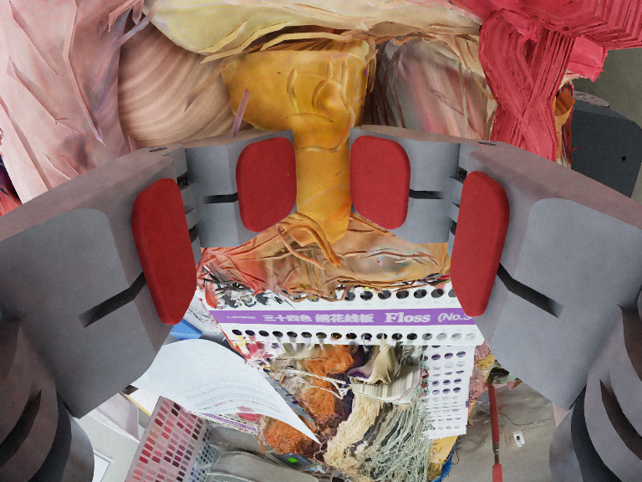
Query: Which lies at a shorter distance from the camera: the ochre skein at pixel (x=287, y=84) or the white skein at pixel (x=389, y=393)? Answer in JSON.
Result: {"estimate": "ochre skein"}
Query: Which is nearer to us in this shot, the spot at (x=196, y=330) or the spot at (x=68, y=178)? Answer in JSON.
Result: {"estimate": "spot at (x=68, y=178)"}
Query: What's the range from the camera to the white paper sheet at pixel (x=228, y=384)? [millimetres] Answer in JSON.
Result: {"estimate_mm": 493}
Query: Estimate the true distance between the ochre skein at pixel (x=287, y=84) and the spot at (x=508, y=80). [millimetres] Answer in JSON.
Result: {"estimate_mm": 79}
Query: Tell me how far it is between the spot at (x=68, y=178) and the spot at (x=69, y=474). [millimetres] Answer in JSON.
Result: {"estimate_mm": 87}
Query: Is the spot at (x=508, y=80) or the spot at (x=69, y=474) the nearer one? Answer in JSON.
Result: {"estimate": "spot at (x=69, y=474)"}
